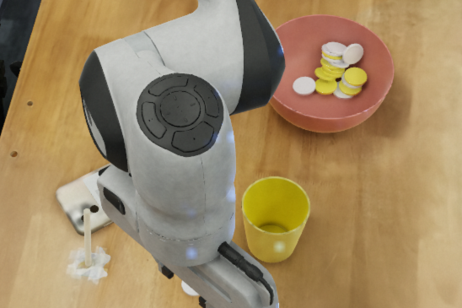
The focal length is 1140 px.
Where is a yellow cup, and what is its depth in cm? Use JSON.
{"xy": [267, 204], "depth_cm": 133.1}
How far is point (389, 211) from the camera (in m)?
1.37
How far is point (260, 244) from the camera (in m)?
1.28
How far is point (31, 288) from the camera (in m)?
1.31
